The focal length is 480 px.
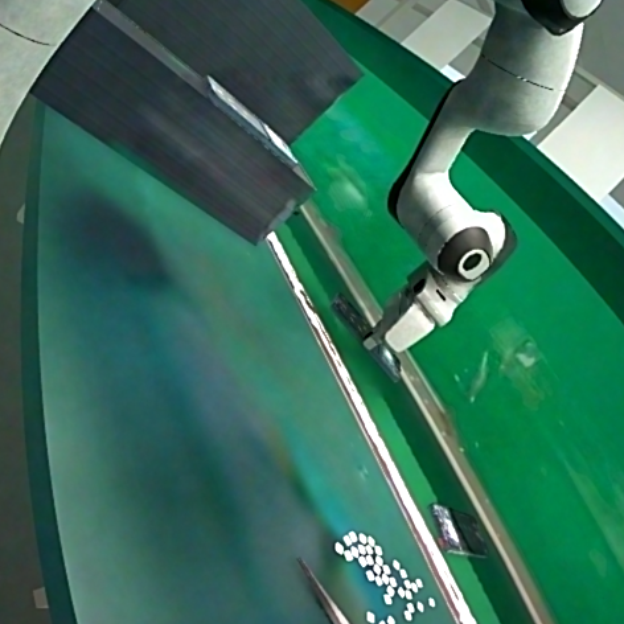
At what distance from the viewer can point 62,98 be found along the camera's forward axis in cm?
48.4

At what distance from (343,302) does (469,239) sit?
0.29 meters

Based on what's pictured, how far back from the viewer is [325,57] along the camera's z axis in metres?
0.75

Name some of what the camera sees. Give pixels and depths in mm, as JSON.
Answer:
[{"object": "dark phone", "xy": [385, 362], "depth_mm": 805}]

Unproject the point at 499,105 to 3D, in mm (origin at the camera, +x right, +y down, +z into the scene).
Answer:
(213, -218, 465)

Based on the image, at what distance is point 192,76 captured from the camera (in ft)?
1.92

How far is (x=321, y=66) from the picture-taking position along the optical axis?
760 millimetres

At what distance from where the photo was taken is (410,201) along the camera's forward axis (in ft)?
2.17

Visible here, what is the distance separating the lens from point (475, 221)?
24.13 inches

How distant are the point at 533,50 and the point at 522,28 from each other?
0.03m

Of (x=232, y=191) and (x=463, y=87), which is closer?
(x=463, y=87)

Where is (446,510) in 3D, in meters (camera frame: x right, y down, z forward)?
(0.221, 0.326, 0.717)

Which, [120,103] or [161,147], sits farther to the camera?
[161,147]

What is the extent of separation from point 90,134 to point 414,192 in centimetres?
45.3

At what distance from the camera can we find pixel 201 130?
0.58 meters

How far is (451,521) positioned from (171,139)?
71.2 centimetres

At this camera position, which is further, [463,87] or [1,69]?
[463,87]

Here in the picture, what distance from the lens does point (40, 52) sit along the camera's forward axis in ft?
0.80
